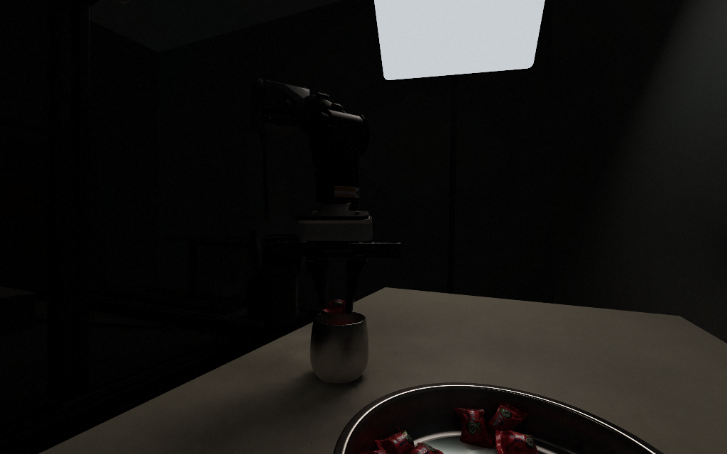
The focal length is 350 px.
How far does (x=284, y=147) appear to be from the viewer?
2.205 ft

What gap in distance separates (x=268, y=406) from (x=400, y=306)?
47.1 cm

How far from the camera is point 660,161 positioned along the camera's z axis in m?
1.24

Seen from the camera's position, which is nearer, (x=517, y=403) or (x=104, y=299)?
(x=517, y=403)

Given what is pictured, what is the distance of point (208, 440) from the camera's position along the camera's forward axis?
0.31 metres

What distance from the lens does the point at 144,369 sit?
509 mm

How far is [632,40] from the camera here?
1.41 metres

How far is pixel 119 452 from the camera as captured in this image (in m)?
0.29

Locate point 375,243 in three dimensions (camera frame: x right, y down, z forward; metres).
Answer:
(0.016, 0.021, 0.436)

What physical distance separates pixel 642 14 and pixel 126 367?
194.4 cm

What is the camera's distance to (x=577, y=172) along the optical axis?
6.319 ft

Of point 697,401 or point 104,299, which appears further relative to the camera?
point 104,299

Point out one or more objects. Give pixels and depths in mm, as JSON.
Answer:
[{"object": "small steel cup", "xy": [345, 352], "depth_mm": 410}, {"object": "red candy", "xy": [505, 421], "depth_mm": 309}]

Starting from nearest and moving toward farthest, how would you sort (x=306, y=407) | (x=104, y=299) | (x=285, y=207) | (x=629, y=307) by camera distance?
1. (x=306, y=407)
2. (x=285, y=207)
3. (x=104, y=299)
4. (x=629, y=307)

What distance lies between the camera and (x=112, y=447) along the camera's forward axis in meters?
0.30

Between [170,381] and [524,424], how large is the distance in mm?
476

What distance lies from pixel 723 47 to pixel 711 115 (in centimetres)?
18.3

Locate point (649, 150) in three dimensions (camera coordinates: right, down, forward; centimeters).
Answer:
(106.9, -28.5, 130.4)
